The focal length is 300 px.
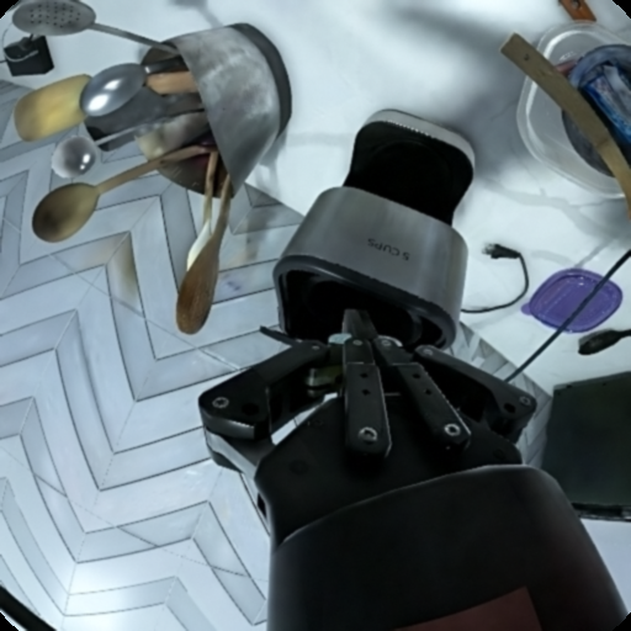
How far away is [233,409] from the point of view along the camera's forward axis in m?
0.082

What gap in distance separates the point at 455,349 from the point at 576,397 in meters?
0.419

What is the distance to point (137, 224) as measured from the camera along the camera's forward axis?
15.78 inches

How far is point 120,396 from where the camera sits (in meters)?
0.337

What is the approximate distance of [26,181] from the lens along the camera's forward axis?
1.066ft

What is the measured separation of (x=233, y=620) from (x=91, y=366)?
458 mm

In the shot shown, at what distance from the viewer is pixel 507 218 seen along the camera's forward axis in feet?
1.121

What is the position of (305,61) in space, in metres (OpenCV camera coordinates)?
(-0.012, -0.297, 0.260)

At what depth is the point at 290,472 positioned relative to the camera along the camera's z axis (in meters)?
0.067

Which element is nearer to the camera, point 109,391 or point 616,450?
point 109,391

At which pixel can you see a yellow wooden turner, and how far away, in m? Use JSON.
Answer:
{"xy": [49, 105], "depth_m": 0.155}

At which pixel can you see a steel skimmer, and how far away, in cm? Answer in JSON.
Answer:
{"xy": [144, 41], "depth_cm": 14.9}

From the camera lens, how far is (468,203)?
355mm

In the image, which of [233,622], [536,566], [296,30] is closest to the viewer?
[536,566]

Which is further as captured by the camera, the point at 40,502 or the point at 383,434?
the point at 40,502

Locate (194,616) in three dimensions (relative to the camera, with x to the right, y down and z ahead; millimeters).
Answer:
(-191, 475, 269)

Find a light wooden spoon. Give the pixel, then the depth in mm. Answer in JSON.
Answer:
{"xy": [533, 62], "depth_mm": 124}

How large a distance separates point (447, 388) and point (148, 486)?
15.85 inches

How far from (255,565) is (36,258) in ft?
1.923

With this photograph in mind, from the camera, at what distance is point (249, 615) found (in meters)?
0.301

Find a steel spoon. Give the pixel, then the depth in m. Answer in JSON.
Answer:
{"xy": [96, 100], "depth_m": 0.177}

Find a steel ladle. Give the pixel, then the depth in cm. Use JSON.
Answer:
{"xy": [80, 159], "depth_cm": 22.1}
